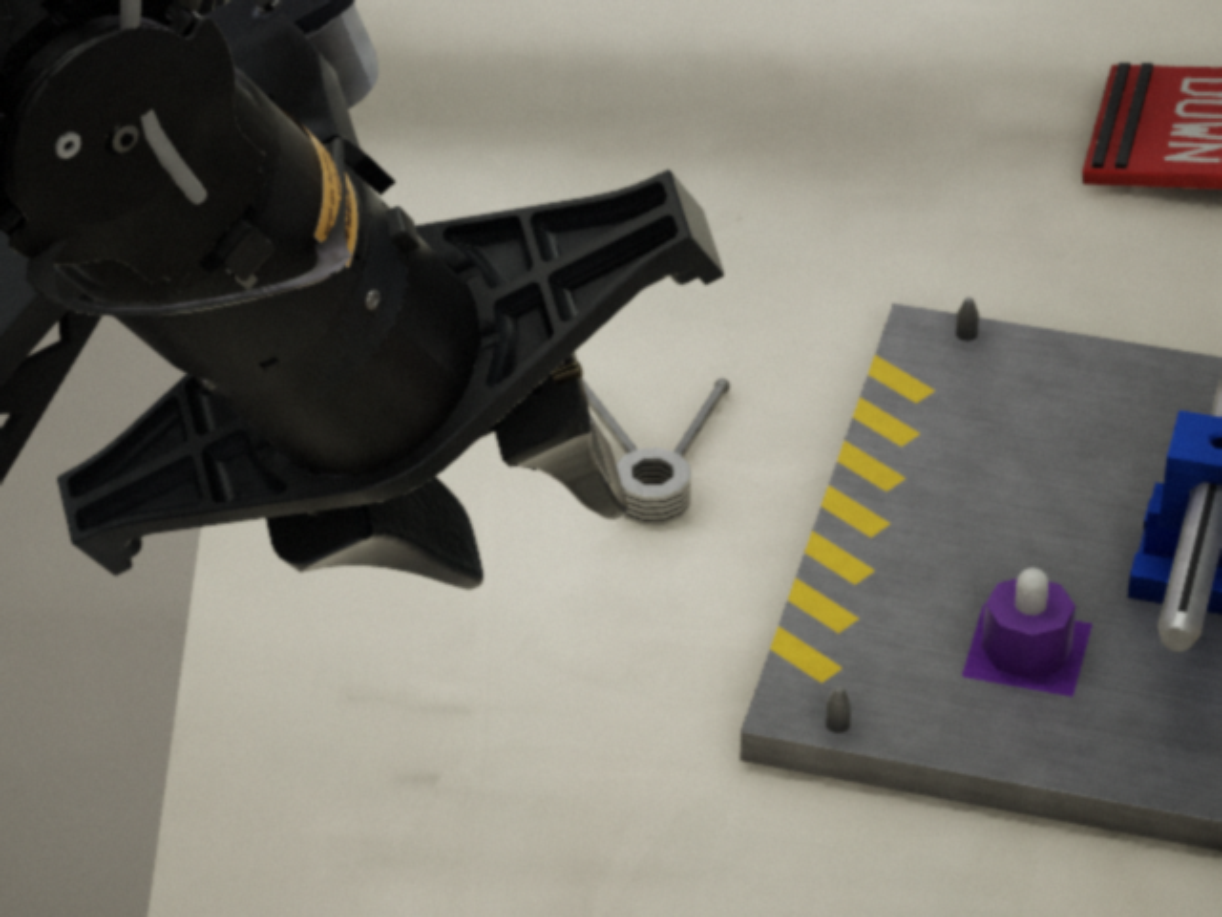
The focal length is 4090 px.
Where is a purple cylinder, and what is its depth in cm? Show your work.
Pixel: (1024, 610)
Edges: (1023, 678), (1034, 567)
Size in pixels = sqrt((1034 - 1023)^2 + (678 - 567)^2) = 112 px
Actual size ≈ 3.3 cm
Depth = focal length * actual size / size in pixels = 4090 * 3.3 / 112 = 120.5 cm
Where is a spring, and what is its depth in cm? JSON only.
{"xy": [650, 490], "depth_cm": 123.5}
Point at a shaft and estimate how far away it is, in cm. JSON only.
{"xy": [1198, 587], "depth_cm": 114.0}
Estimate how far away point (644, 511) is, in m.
1.24
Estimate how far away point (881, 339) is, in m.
1.29
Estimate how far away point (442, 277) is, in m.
0.91
